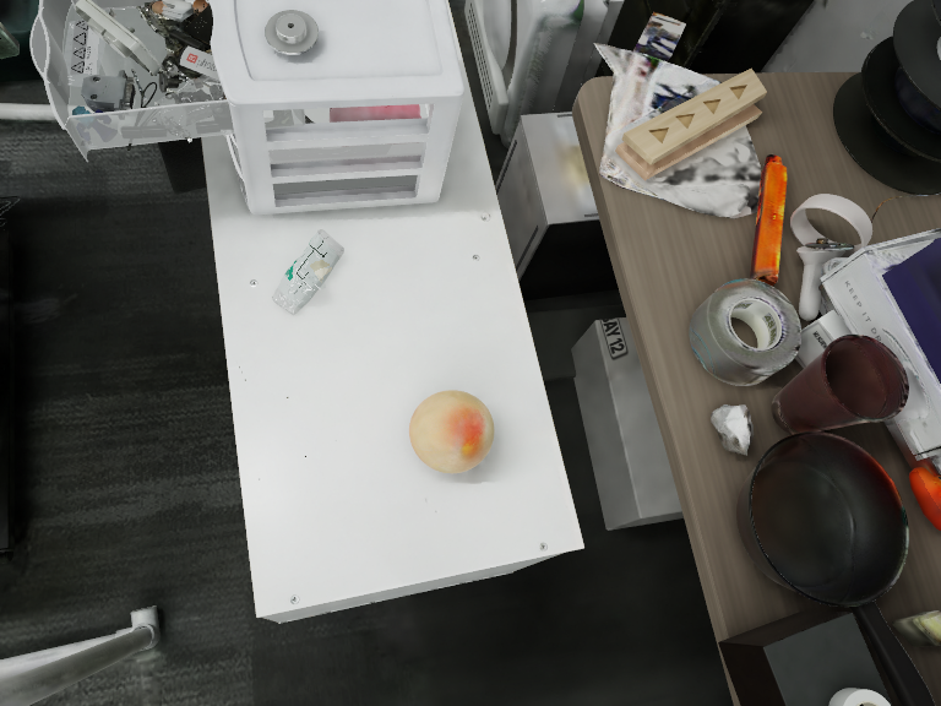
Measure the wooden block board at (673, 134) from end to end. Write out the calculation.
Physical span ≈ 20.7 cm
Endpoints: (625, 161), (763, 85)
Span in the image = √((763 - 625)² + (161 - 85)²) = 158 px
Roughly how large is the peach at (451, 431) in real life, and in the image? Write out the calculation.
Physical span ≈ 7.3 cm
Endpoints: (422, 460), (481, 402)
Span in the image = √((481 - 422)² + (460 - 402)²) = 83 px
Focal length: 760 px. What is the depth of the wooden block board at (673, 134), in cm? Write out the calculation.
Depth = focal length × physical span / span in the image = 760 × 20.7 / 158 = 99.6 cm
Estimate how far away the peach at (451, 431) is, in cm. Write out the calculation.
Depth = focal length × physical span / span in the image = 760 × 7.3 / 83 = 66.8 cm
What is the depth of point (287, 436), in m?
0.691
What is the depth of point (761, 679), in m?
0.714
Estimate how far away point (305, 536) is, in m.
0.664
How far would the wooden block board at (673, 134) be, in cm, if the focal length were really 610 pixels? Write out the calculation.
Depth = focal length × physical span / span in the image = 610 × 20.7 / 158 = 79.9 cm
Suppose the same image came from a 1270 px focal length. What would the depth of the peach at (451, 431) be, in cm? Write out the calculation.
Depth = focal length × physical span / span in the image = 1270 × 7.3 / 83 = 111.7 cm
